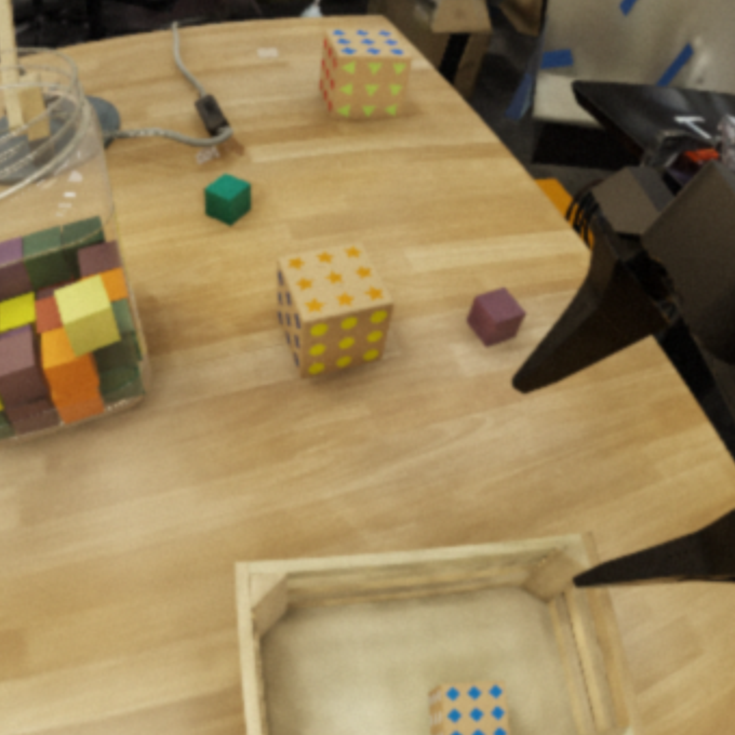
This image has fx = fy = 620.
The range from the camera to the small purple cube at [496, 323] is 38.2 centimeters.
Going straight from the small patterned cube at [468, 720] to the small purple cube at [496, 323] covers 23.8 centimeters.
The Euclidean distance from the spot at [506, 565] to the medium cube at [344, 316] measures 15.6 centimeters.
The camera's distance to the spot at [383, 182] comes out to 50.3 centimeters.
The vector from the spot at [418, 362] to the spot at [509, 191] has a length of 22.1 centimeters.
The camera's distance to the small patterned cube at [468, 720] comes out to 22.9 centimeters.
The distance from the spot at [135, 688] to the spot at [487, 411] is 25.3 centimeters.
The distance from the camera to the medium cube at [344, 316] is 33.5 centimeters.
